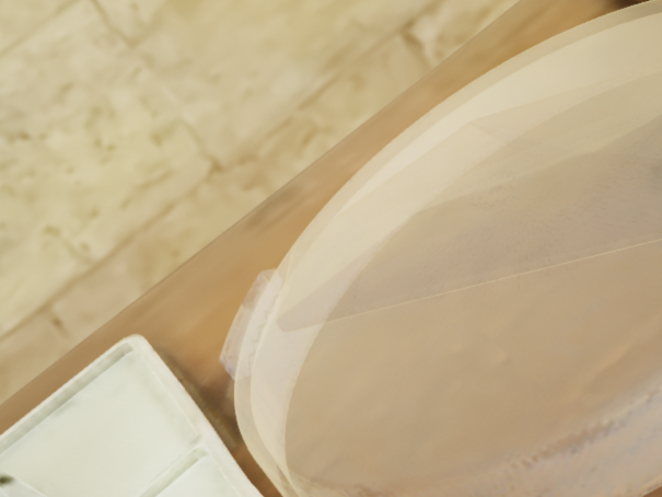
- How far do you reckon the spot at pixel (232, 463) is from the clear plastic lid at (431, 331)? (Unit: millimetres)
- 41 mm
- what depth is the clear plastic lid at (431, 331) at
(Unit: millimetres)
- 307 mm
- What's the distance to the spot at pixel (103, 488) from the camera position? (Unit: millimetres)
- 350 mm
- How much more distant than the spot at pixel (232, 463) is the spot at pixel (264, 223)? (Unit: millimetres)
- 85 mm
- What is the Euclidean distance between the spot at pixel (225, 242) and the spot at pixel (264, 223)? (Unit: millimetres)
- 9 mm
- Which object has the greater depth, the spot at pixel (225, 242) or the spot at pixel (89, 476)?
- the spot at pixel (225, 242)
- Find the distance between the spot at pixel (32, 457) and the camera. (Unit: millimetres)
- 377 mm
